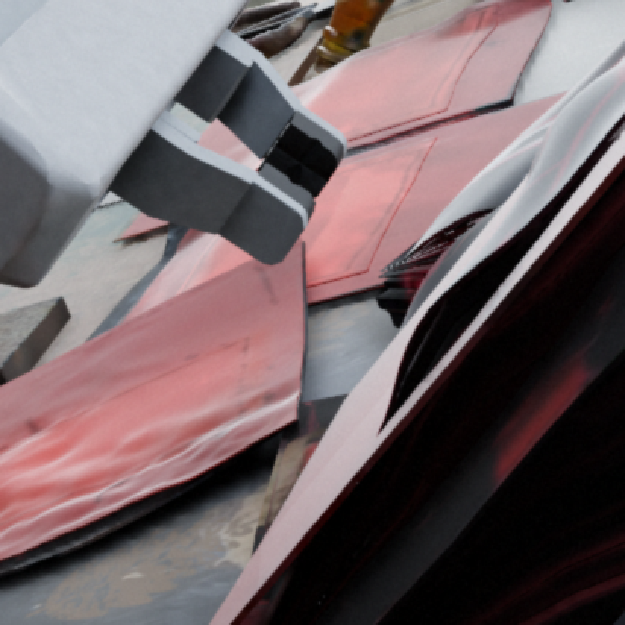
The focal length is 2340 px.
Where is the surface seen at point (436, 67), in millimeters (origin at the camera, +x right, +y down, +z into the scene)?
(72, -143, 1366)

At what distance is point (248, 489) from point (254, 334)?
5.76 inches

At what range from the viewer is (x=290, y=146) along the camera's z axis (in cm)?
63.4

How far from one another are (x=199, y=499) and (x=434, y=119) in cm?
41.5

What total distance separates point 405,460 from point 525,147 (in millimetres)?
346

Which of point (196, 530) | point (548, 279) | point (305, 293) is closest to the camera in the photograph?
point (548, 279)

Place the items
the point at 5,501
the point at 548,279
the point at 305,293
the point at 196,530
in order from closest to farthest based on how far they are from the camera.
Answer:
the point at 548,279
the point at 196,530
the point at 5,501
the point at 305,293

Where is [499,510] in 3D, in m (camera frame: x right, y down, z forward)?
(0.051, 0.054, 0.643)

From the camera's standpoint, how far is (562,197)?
627 mm

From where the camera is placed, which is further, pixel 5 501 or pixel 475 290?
pixel 5 501

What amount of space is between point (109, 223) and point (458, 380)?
0.770m

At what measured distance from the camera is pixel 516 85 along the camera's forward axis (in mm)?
1269

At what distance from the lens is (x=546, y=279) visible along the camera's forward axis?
62.5 cm

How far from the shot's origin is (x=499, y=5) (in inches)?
56.29

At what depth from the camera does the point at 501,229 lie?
0.659 metres

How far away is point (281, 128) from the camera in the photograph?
2.105 ft

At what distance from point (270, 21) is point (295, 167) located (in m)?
1.072

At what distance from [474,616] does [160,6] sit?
0.618 feet

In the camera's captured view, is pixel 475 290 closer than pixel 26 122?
No

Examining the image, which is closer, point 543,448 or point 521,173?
point 543,448

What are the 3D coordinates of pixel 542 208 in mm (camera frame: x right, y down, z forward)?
(62, -28, 627)

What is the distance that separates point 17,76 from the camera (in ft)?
1.790

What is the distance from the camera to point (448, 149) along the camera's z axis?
1.204 meters
